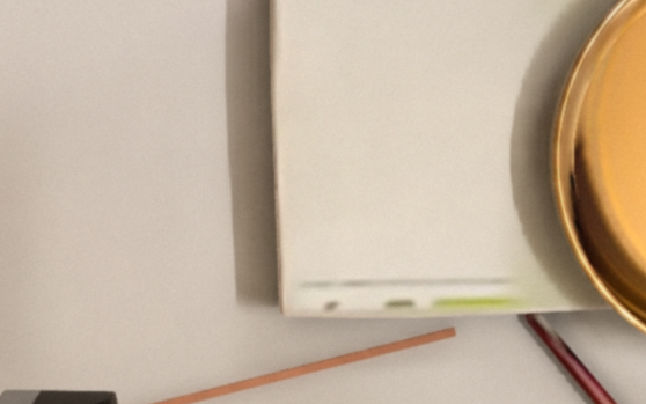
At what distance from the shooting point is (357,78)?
36.0cm

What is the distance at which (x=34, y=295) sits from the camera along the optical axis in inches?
15.21

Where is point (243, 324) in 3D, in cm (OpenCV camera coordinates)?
(-3.0, 4.6, 39.3)

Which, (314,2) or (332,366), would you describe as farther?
(332,366)

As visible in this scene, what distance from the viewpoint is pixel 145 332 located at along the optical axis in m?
0.391

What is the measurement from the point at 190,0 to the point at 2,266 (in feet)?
0.397

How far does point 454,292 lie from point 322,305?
0.047 metres

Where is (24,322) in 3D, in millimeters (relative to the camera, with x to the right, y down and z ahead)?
(-111, 45, 387)

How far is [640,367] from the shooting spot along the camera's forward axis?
406 mm

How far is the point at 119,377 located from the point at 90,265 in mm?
44

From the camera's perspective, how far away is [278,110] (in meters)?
0.358

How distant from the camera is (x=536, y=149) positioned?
1.206 ft

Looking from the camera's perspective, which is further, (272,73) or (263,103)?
(263,103)

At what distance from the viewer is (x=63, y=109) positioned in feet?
1.253

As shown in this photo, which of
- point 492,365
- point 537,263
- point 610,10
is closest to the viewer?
point 610,10

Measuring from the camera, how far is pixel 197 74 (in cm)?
38.5
